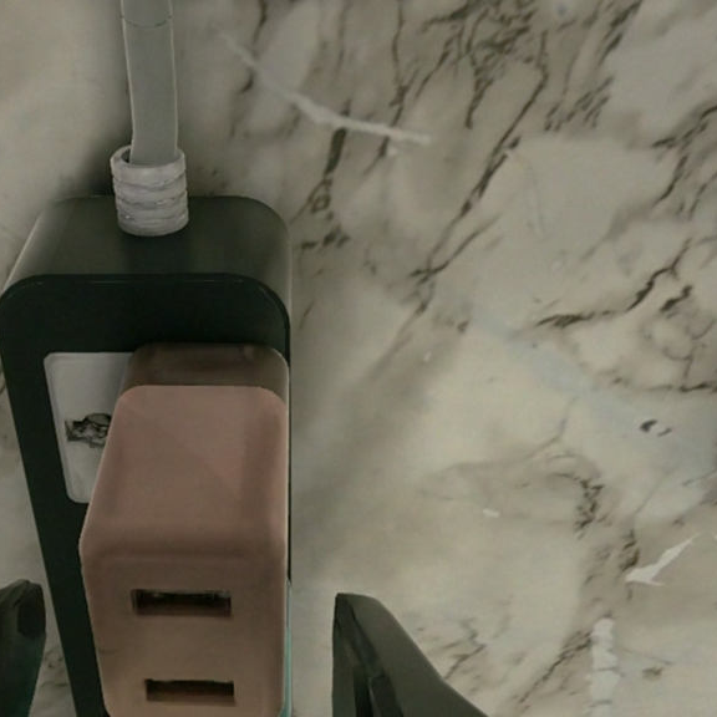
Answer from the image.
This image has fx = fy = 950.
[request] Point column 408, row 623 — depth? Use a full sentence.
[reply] Point column 408, row 623 sits 24.0 cm from the camera.
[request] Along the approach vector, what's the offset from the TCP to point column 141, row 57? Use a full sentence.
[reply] The fingertips would draw level with point column 141, row 57 after a forward move of 5.2 cm.
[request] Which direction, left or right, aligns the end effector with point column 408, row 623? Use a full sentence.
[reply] To center on point column 408, row 623, the arm must translate right.
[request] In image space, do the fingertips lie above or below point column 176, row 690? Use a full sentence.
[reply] In the frame, the fingertips are above point column 176, row 690.
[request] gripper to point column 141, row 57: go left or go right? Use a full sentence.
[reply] For alignment with point column 141, row 57, the direction of travel is left.
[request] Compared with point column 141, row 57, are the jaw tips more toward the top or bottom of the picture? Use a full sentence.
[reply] The jaw tips are nearer the bottom of the picture than point column 141, row 57.
